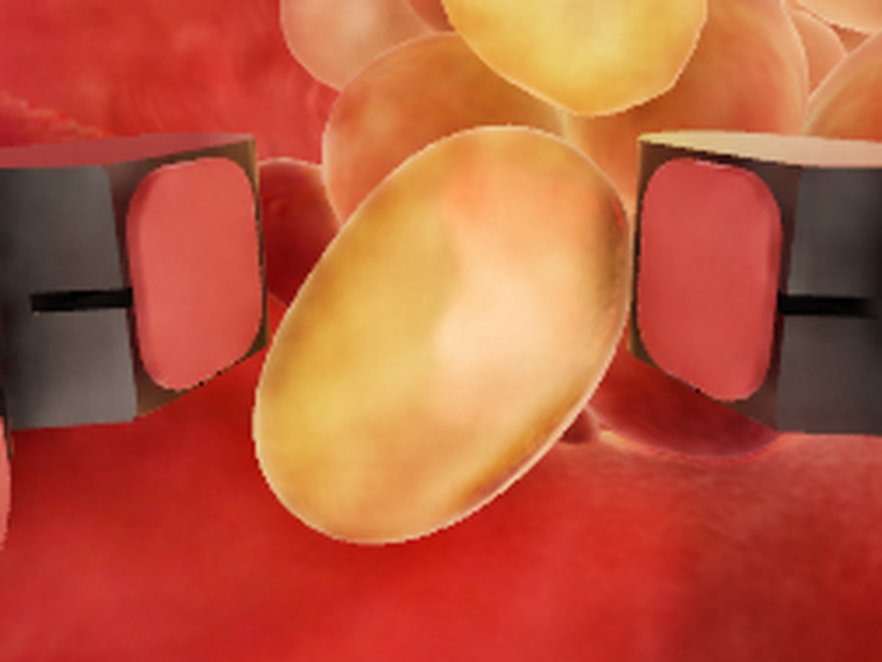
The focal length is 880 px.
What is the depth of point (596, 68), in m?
0.17
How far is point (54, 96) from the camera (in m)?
0.19
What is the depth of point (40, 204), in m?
0.12
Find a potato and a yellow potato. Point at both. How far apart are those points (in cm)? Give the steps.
Potato: at (495, 362), depth ≈ 14.4 cm
Yellow potato: at (551, 12), depth ≈ 16.2 cm
Difference across the image ≈ 6.5 cm
Depth difference = 16.2 - 14.4 = 1.8 cm
Straight-line distance = √(difference across the image² + depth difference²) = √(6.5² + 1.8²) = 6.7 cm
